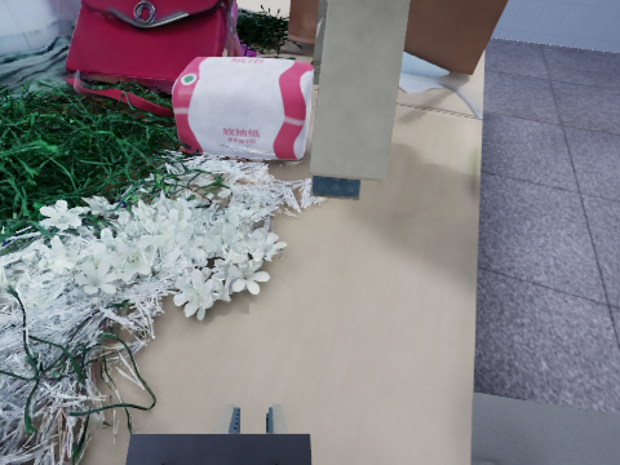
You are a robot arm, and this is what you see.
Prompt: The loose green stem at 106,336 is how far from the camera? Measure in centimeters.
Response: I'd estimate 22.5 cm.

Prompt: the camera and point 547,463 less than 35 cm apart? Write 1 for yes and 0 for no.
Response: 0

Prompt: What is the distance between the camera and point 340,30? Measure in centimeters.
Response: Depth: 9.1 cm.

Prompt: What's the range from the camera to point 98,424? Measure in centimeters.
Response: About 19.6 cm from the camera.

